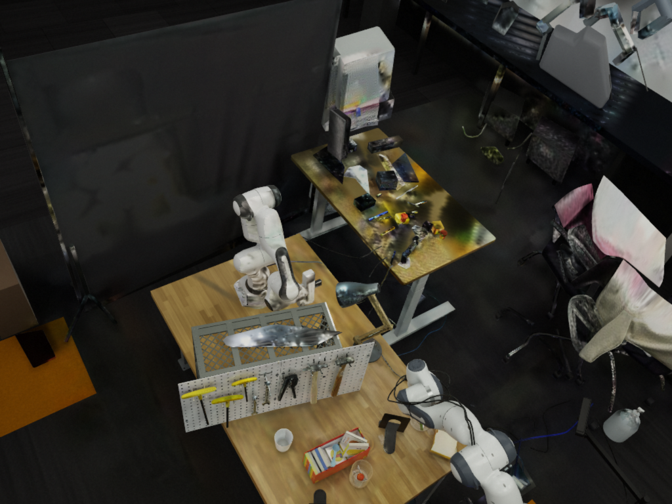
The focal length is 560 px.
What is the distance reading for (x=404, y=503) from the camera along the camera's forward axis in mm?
2319

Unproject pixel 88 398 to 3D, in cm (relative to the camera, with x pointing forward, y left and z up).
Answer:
(318.1, 141.4, -83.9)

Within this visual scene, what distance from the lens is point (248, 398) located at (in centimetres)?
235.8

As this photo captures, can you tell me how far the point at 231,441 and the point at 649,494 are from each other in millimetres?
2479

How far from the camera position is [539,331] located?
391.4 cm

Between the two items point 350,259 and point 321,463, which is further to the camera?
point 350,259

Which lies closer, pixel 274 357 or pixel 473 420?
pixel 473 420

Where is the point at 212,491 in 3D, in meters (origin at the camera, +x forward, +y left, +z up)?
(2.933, 0.653, -1.262)

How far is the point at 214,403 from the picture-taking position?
2218 mm

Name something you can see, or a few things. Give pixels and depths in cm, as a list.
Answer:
- shiny silver wrap (256,340): 226.9 cm
- desk lamp (345,291): 243.6 cm
- black bookend (387,446): 246.9 cm
- book holder box (331,443): 238.9 cm

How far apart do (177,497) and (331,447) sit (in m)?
1.04

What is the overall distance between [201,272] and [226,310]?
0.29 m

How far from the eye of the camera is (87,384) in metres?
3.24

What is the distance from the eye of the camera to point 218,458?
305.0 cm

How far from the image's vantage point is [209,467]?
3012 mm

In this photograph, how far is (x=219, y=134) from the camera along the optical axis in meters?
3.28

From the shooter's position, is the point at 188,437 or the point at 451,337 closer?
the point at 188,437

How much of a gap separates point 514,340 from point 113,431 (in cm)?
260.6
